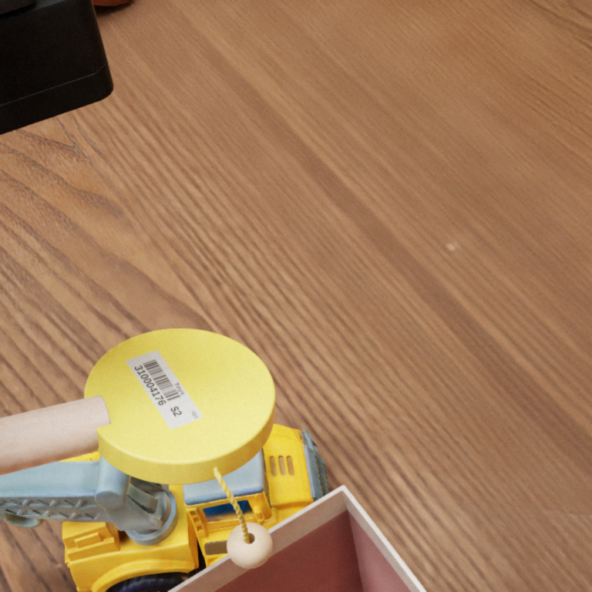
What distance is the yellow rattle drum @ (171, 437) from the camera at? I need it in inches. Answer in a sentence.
Along the camera's viewing axis, the yellow rattle drum @ (171, 437) is 14.1 in out.
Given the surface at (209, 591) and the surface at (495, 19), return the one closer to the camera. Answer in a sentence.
Of the surface at (209, 591) and the surface at (495, 19), the shallower in depth is the surface at (209, 591).
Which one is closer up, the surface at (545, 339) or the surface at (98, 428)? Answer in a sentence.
From the camera's viewpoint, the closer of the surface at (545, 339) and the surface at (98, 428) is the surface at (98, 428).
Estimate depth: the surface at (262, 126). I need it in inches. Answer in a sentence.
From the viewpoint of this photo, the surface at (262, 126) is 27.5 in away.
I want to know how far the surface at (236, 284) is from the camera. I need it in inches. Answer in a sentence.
The surface at (236, 284) appears at a camera distance of 25.3 in.
